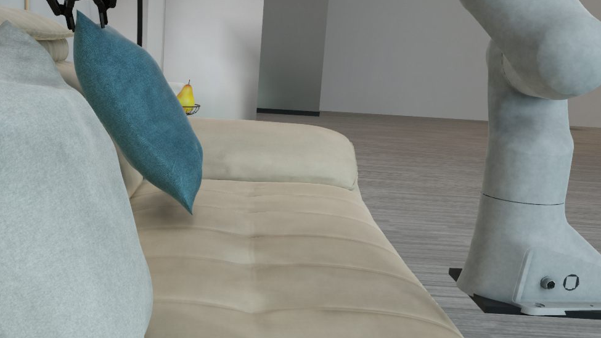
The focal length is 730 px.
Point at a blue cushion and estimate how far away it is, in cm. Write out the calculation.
Position in the image: (164, 160)
Opposite edges: (76, 10), (195, 196)
Size in pixels = √((195 - 76)² + (196 - 10)²) = 221 px
Real size ≈ 40.0 cm
Distance from the camera = focal length · real size / size in pixels = 730 · 40.0 / 221 = 132.1 cm
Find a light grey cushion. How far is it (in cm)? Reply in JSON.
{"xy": [3, 263], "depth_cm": 55.7}
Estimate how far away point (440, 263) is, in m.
2.736
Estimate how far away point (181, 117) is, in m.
1.521
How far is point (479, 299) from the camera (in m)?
0.991
